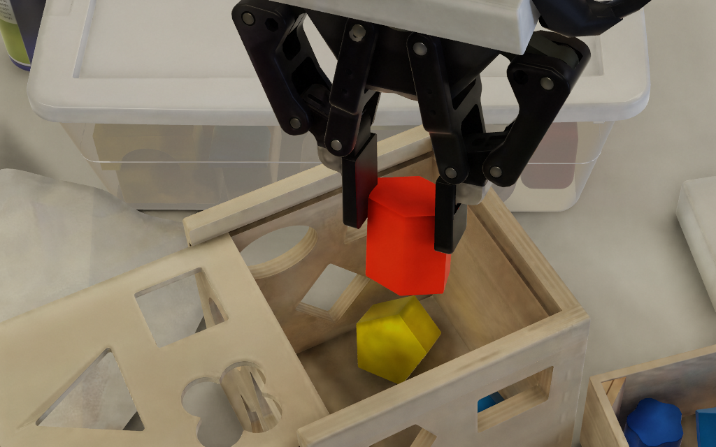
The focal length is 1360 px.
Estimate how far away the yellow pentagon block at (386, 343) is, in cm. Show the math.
Physical size ≈ 4.6 cm
Edges: (365, 370), (420, 303)
Apparent size = √((420 − 365)² + (370 − 303)²) = 87 px
Distance from the camera = focal length × physical size ÷ apparent size = 1360 × 4.6 ÷ 87 = 71.9 cm
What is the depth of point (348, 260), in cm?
71.4
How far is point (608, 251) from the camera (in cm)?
79.7
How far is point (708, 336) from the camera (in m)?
0.76
